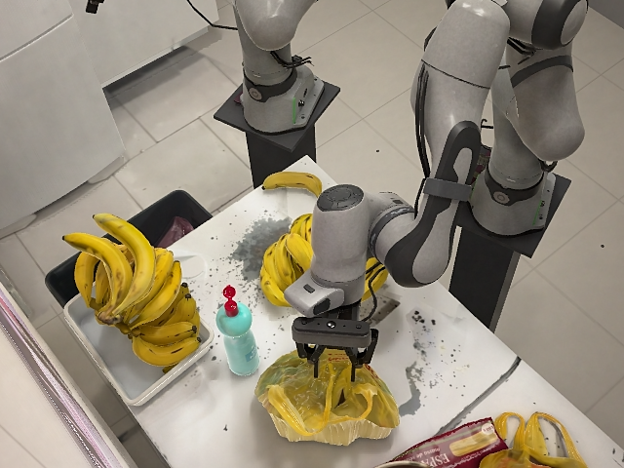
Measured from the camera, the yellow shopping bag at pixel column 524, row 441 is 1.44 metres away.
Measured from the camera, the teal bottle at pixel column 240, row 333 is 1.40 metres away.
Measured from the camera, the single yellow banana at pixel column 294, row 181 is 1.78 metres away.
